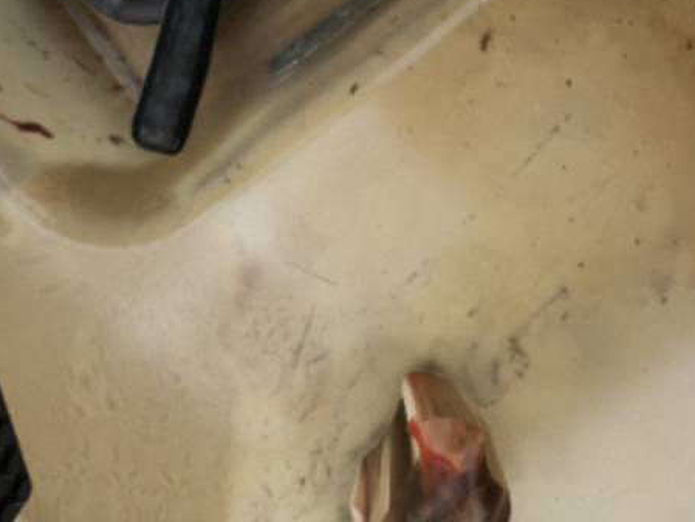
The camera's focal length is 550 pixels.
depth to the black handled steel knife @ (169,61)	25.2 cm
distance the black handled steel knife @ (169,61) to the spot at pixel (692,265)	26.2 cm
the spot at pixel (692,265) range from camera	26.3 cm
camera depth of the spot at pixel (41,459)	26.6 cm
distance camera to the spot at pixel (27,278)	25.4 cm
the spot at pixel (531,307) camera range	26.3 cm
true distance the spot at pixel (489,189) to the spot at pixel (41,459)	25.2 cm
